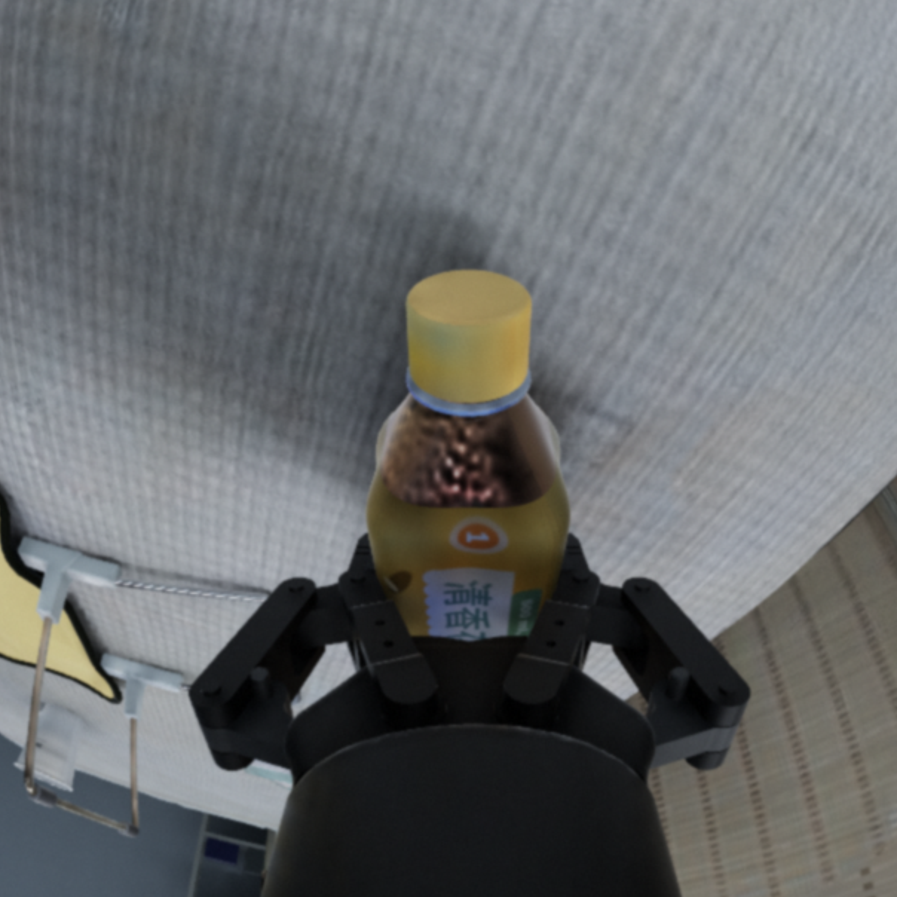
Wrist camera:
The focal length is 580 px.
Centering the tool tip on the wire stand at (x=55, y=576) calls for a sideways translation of 22.4 centimeters left.
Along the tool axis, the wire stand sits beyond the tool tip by 2.9 centimeters.
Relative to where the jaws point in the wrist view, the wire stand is 4.7 centimeters down.
